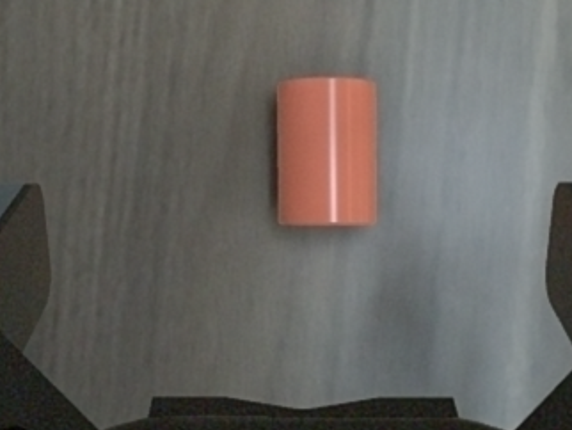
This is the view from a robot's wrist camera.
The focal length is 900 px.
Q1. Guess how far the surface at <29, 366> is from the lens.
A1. ~8.7 centimeters

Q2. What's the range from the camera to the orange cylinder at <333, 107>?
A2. ~21.5 centimeters

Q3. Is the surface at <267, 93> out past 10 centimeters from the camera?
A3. yes

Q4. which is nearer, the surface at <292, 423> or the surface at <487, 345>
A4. the surface at <292, 423>

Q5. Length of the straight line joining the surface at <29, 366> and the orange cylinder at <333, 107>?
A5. ~13.9 centimeters

